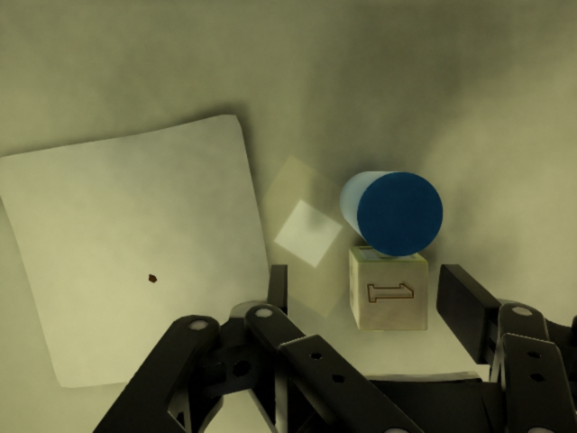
Moving forward 1.7 cm along where it's aimed, does the hand stay short of the surface at (102, 262)? Reply YES or NO.
Answer:
YES
Depth to the surface at (404, 335), please. Use a full sentence.
Answer:
In camera coordinates, the surface at (404, 335) has a depth of 19.9 cm.
The surface at (192, 10) within 10 cm of the fingers' ends? Reply YES or NO.
Answer:
NO
am I lined up on the surface at (404, 335) to within 2 cm
Reply YES or NO.
Answer:
NO
Q: lateral offset of the surface at (102, 262) from the end effector's fingertips. Use a full sentence.
Answer:
With respect to the gripper tips, the lateral displacement of the surface at (102, 262) is 12.4 cm to the left.
